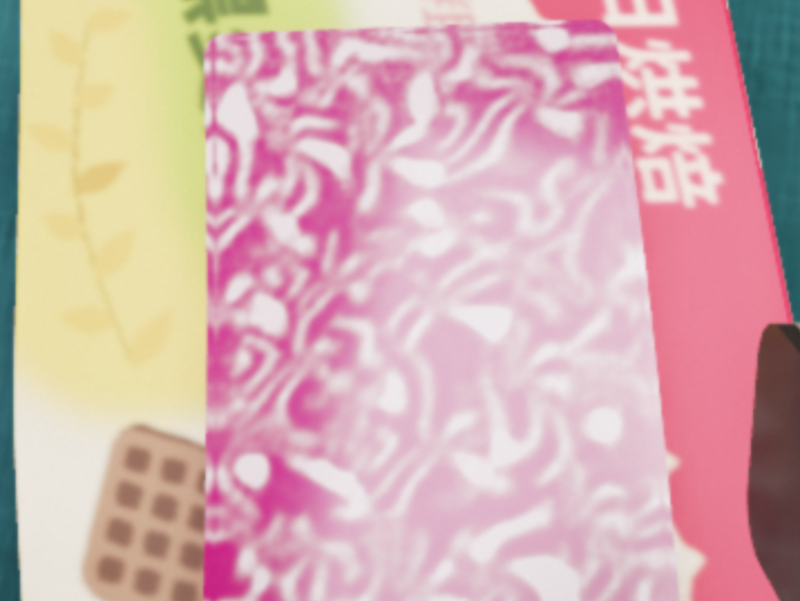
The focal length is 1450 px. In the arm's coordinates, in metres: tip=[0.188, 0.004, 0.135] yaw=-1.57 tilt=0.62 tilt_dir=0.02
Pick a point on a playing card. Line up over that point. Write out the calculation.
Playing card: pixel (526, 425)
Spot straight below the gripper: (321, 484)
Error right in the picture ≈ 0.026 m
Error up in the picture ≈ 0.007 m
Picture right, in the arm's axes = (cos(yaw), sin(yaw)) = (cos(-1.57), sin(-1.57)) = (0.001, -1.000)
Picture up, in the arm's axes = (-sin(yaw), cos(yaw)) = (1.000, 0.001)
Move = error right * picture right + error up * picture up = 0.026 * (0.001, -1.000) + 0.007 * (1.000, 0.001) = (0.007, -0.026) m
Goal = tip + move = (0.188, 0.004) + (0.007, -0.026) = (0.195, -0.022) m
Distance to move = sqrt(0.007^2 + (-0.026)^2) = 0.027 m
Lined up before the move (within 0.02 m)? 0.027 >= 0.02, so no
